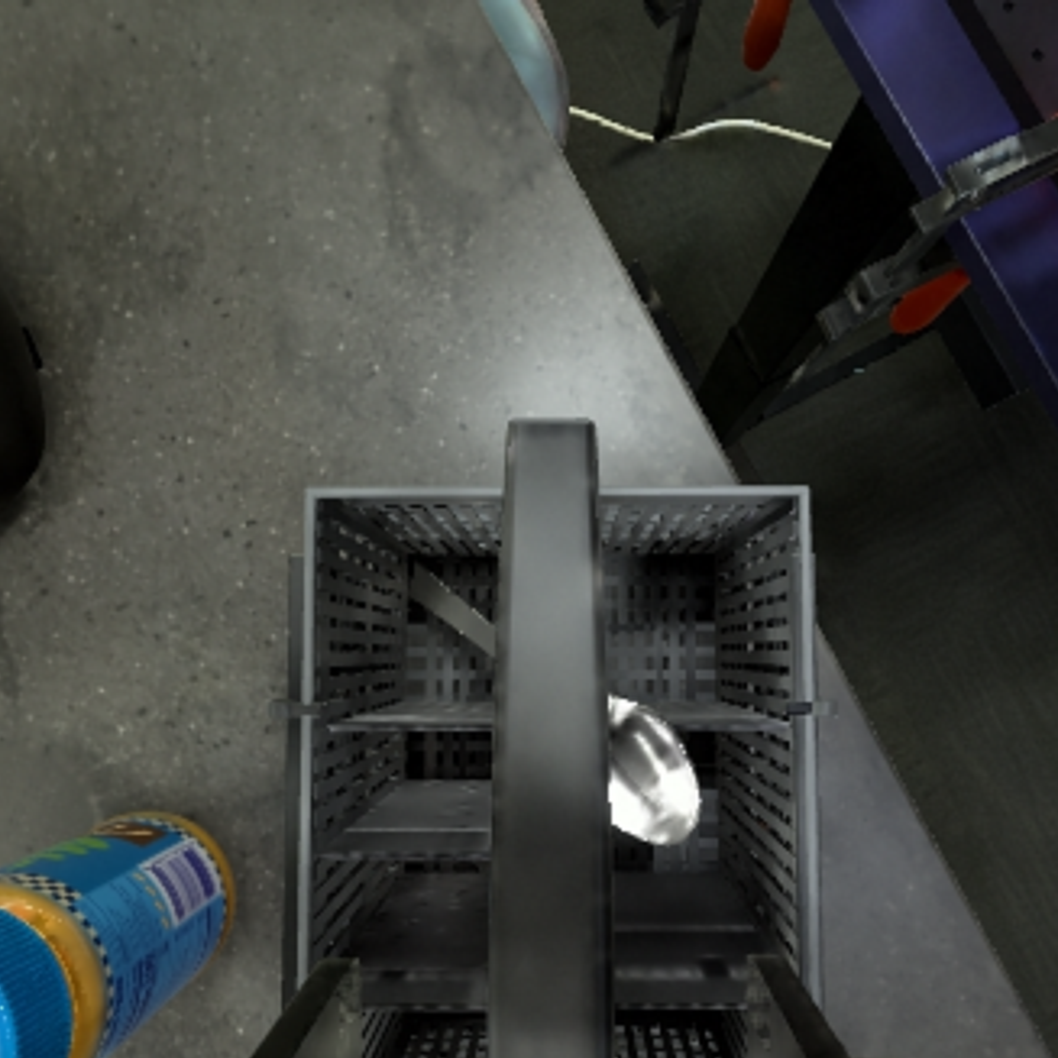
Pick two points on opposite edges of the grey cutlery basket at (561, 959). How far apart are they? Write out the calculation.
Real size ≈ 15.4 cm
Edge pixels: (284, 791), (818, 791)
Size in pixels = 818 - 284 = 534 px
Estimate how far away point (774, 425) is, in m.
1.319
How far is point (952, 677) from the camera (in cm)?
129.3
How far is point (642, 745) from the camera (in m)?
0.233
